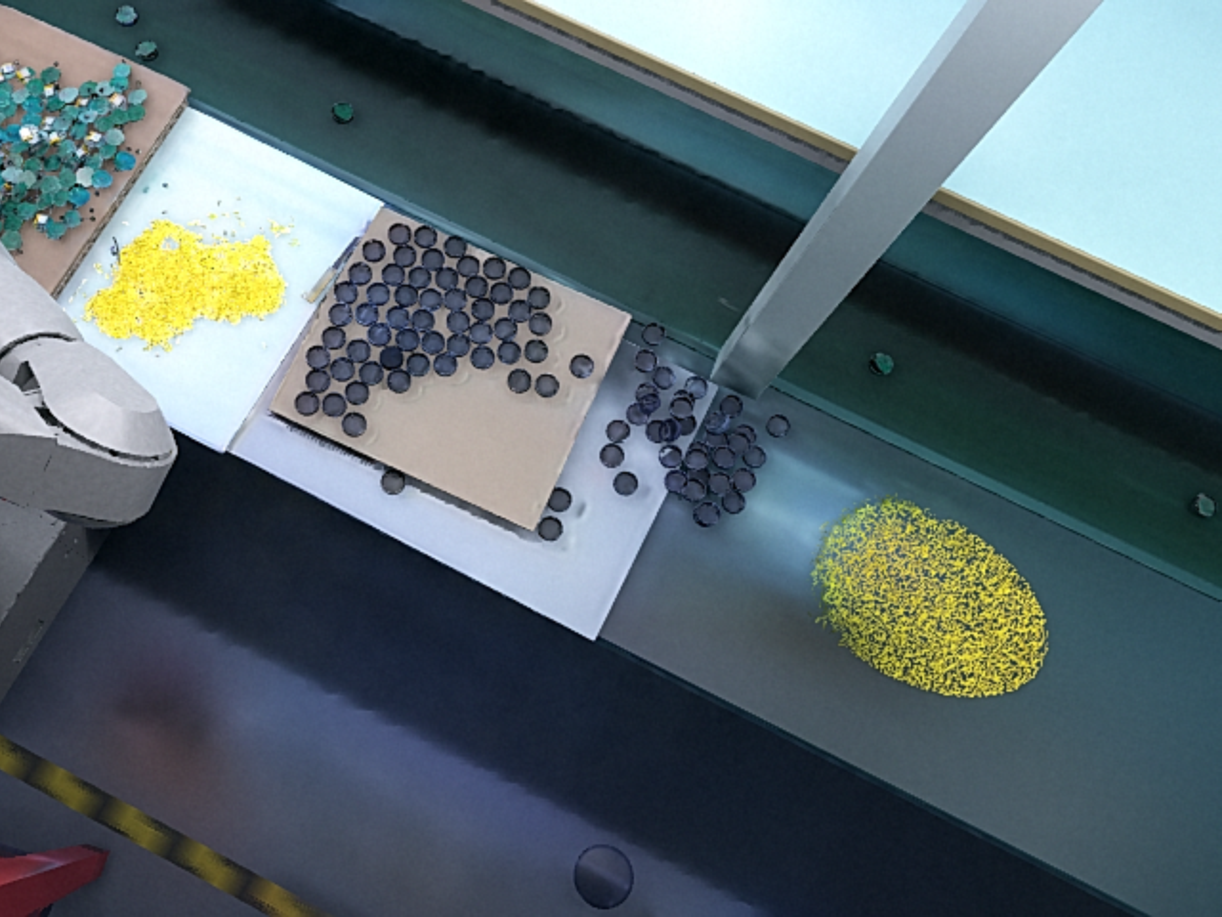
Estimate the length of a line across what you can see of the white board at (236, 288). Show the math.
Real size: about 29.2 cm
Edges: (116, 211), (301, 330)
Size in pixels = sqrt((301 - 116)^2 + (330 - 211)^2) = 220 px
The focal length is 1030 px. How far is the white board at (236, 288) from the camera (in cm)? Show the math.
Distance from the camera = focal length * real size / size in pixels = 1030 * 29.2 / 220 = 136.7 cm
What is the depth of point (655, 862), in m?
1.81
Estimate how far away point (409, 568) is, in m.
1.94
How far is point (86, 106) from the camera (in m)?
1.33
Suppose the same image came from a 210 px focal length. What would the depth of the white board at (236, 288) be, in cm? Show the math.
Distance from the camera = focal length * real size / size in pixels = 210 * 29.2 / 220 = 27.9 cm
